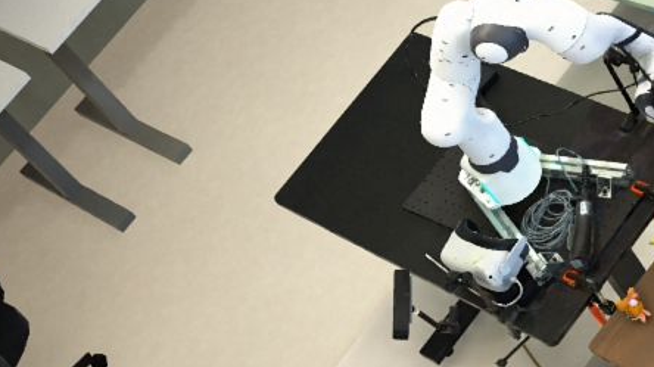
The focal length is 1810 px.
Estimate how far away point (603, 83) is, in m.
5.562
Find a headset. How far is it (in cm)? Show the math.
Pixel: (492, 257)
Edges: (445, 247), (518, 272)
Span in pixels = sqrt((518 - 445)^2 + (272 - 247)^2) = 77 px
Physical span ≈ 18.5 cm
Distance = focal length * physical span / span in pixels = 1810 * 18.5 / 77 = 434.9 cm
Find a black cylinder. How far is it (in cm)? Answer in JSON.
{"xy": [579, 243], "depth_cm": 409.7}
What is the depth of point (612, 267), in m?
4.101
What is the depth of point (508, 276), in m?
4.076
